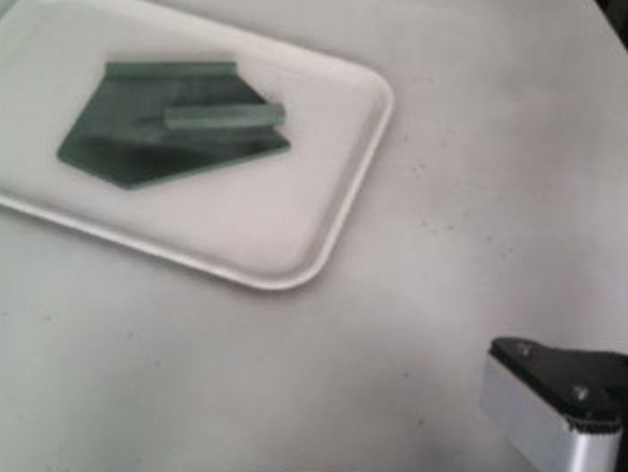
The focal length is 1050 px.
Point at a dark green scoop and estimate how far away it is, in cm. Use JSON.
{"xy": [121, 144], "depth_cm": 62.7}
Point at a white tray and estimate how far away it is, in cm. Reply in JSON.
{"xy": [339, 123], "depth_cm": 66.9}
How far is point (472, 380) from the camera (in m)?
0.558
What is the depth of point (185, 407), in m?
0.527
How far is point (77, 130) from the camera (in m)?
0.630
